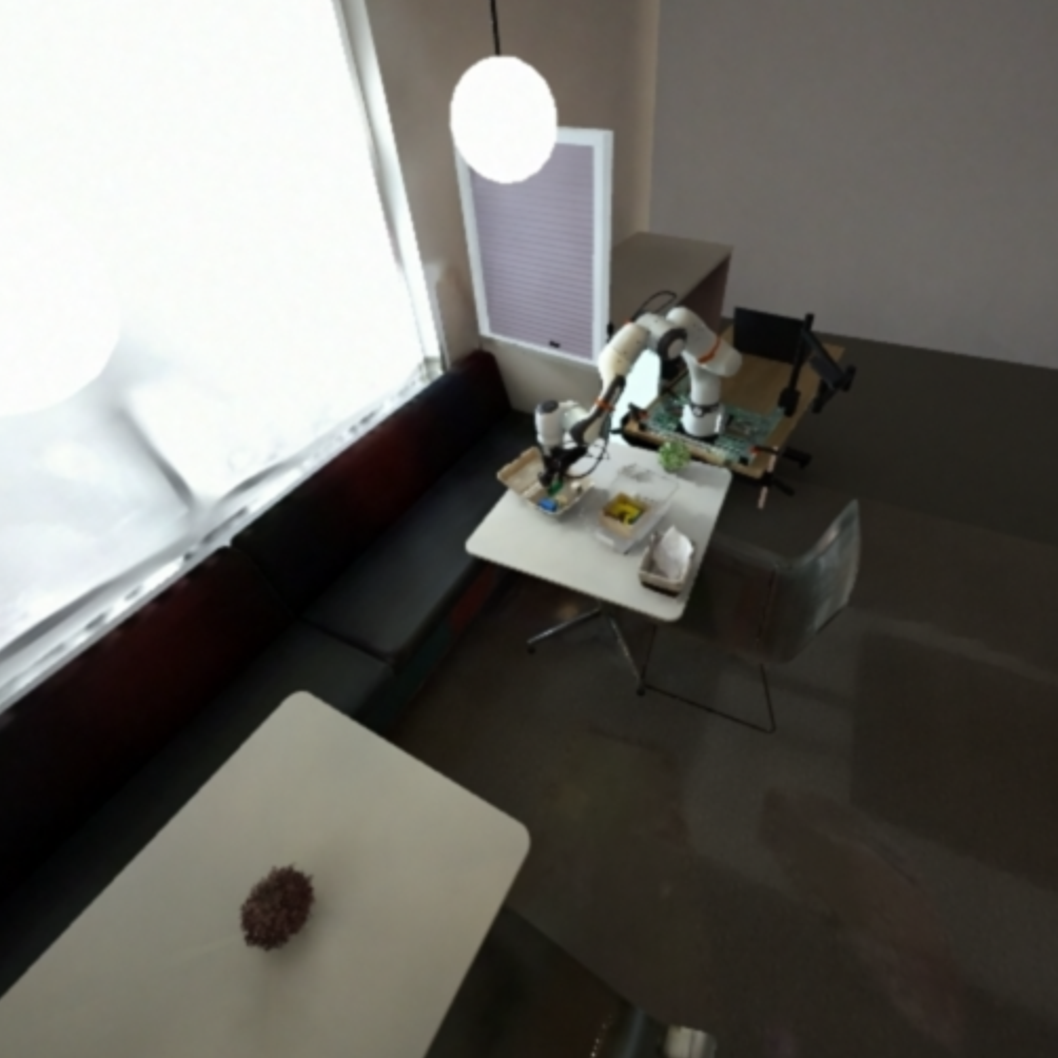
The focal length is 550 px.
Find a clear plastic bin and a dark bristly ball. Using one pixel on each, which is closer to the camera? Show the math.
Clear plastic bin: at (643, 485), depth: about 201.3 cm
Dark bristly ball: at (272, 913), depth: about 104.1 cm
Depths: 104.1 < 201.3
Answer: dark bristly ball
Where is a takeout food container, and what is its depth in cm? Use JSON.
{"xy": [515, 471], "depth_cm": 210.4}
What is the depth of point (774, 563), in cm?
213.4
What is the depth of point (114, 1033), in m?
1.00
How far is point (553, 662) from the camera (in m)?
2.35
